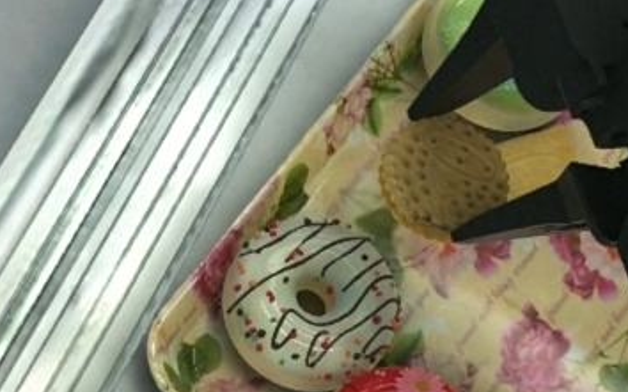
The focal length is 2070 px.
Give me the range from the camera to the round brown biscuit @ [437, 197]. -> Roughly 0.761 m from the viewpoint.
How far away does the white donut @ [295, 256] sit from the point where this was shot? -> Somewhere near 0.805 m.
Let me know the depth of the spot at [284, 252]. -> About 0.804 m.
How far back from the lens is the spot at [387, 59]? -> The camera is 0.871 m from the spot at [387, 59].
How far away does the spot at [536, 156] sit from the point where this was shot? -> Somewhere near 0.871 m.
